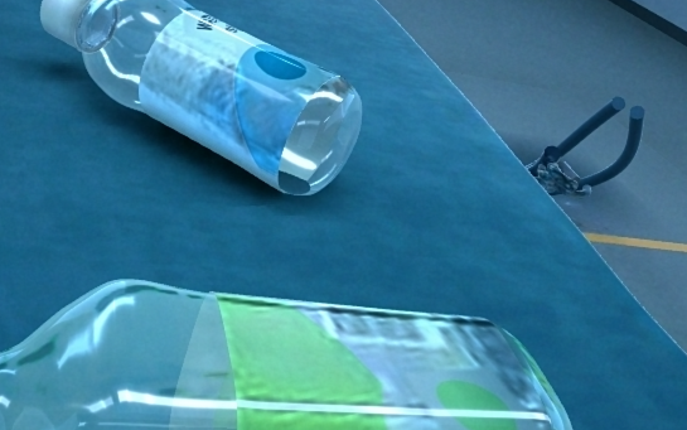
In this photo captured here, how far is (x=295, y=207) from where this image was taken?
352mm

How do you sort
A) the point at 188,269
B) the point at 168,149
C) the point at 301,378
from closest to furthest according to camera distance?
1. the point at 301,378
2. the point at 188,269
3. the point at 168,149

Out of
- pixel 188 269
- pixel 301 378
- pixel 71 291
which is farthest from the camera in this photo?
pixel 188 269

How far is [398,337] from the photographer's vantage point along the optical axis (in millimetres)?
198

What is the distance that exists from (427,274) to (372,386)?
0.523 ft

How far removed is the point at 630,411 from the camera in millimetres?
294

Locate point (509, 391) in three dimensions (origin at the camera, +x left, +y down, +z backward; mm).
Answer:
(-40, 42, -193)

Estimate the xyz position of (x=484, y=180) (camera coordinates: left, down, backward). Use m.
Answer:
(-0.076, -0.018, -0.438)

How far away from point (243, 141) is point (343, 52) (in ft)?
0.779

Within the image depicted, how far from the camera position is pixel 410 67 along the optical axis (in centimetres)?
57.5

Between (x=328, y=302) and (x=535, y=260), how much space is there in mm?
122

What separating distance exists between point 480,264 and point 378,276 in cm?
5.7

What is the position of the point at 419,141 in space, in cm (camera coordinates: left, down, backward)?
(-4.3, -4.1, -45.9)

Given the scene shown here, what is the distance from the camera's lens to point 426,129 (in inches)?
18.86

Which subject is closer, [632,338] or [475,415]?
[475,415]

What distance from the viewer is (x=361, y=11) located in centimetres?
66.6

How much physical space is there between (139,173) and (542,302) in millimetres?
177

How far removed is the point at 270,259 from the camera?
1.022 ft

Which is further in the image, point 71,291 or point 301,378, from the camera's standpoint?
point 71,291

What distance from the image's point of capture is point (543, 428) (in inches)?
7.45

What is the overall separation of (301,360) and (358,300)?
4.97 inches

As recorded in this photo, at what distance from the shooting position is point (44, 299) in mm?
255

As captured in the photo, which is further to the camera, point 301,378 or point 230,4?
point 230,4
